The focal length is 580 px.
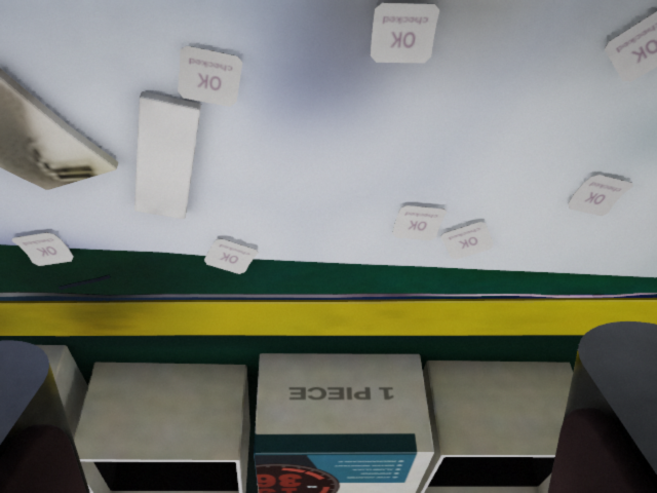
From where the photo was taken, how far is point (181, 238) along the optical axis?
26.4cm

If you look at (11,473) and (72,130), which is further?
(72,130)

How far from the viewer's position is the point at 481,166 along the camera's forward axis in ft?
0.773

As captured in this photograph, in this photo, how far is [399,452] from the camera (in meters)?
0.319

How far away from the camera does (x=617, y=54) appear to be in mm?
197

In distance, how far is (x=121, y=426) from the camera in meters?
0.333

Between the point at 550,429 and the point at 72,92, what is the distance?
0.307 meters

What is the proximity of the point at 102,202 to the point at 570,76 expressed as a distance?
19.1 centimetres

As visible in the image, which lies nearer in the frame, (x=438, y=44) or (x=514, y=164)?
(x=438, y=44)

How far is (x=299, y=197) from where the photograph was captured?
0.246 metres

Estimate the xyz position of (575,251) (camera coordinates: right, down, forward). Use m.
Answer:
(0.118, 0.002, 0.277)

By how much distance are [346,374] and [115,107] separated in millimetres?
208

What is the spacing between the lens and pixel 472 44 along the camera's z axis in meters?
0.195

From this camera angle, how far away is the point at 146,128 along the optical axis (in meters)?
0.210

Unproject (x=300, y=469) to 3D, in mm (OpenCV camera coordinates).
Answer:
(-16, 129, 334)

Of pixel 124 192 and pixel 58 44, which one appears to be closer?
pixel 58 44

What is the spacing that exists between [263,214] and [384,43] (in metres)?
0.094
